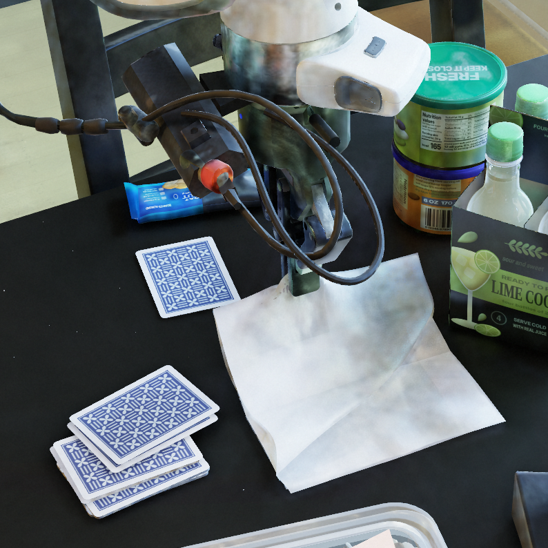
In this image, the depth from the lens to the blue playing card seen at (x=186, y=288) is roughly 1.4 meters.
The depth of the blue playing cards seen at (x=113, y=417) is 1.2 meters.
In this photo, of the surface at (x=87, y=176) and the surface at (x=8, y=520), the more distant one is the surface at (x=87, y=176).
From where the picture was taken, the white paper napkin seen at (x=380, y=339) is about 1.3 meters away.
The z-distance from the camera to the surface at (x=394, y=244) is 1.4 meters.
